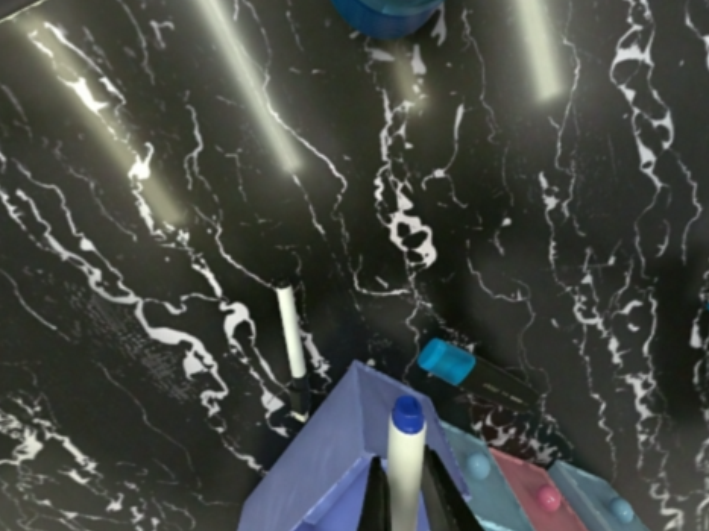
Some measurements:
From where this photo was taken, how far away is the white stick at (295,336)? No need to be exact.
About 21 centimetres

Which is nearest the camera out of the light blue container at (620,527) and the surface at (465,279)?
The surface at (465,279)

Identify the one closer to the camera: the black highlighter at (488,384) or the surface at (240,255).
The surface at (240,255)

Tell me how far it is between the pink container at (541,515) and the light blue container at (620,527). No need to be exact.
About 8 centimetres

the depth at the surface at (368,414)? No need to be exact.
About 19 centimetres

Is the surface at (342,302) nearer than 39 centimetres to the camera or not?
Yes

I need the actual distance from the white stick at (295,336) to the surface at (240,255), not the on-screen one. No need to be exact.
About 6 centimetres

